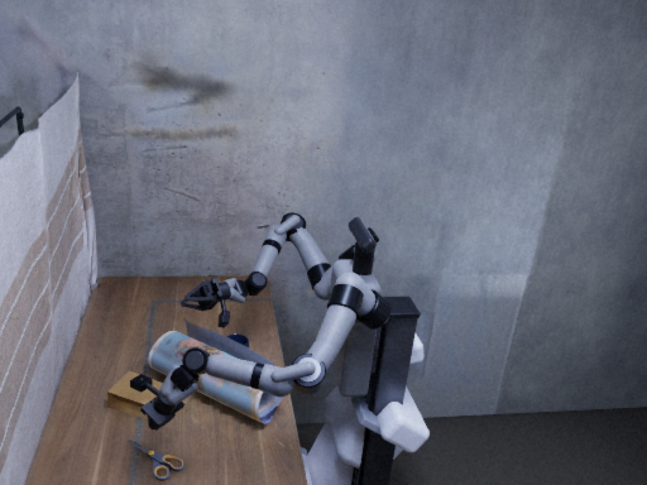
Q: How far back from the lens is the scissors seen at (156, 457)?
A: It's about 1.66 m away.
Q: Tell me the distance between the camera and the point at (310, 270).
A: The camera is 2.00 m from the point at (310, 270).
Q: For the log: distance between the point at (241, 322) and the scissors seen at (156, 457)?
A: 0.76 m
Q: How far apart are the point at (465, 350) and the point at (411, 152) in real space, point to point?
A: It comes to 1.12 m.
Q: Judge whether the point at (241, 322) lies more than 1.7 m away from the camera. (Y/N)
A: Y.
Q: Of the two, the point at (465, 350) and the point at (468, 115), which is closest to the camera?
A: Closer: the point at (468, 115)
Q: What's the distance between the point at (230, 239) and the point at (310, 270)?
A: Around 0.72 m.
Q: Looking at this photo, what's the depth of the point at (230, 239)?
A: 2.61 m, roughly.
